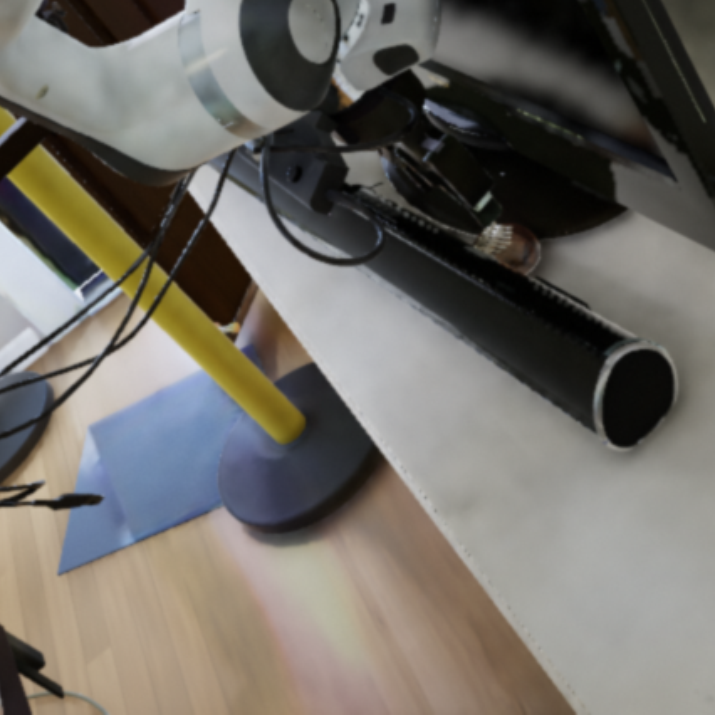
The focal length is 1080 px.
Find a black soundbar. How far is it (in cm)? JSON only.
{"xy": [620, 396], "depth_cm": 74.3}
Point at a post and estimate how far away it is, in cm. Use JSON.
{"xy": [296, 474], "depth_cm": 184.0}
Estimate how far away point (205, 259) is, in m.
2.204
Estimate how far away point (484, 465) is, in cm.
84.0
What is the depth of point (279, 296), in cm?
115.6
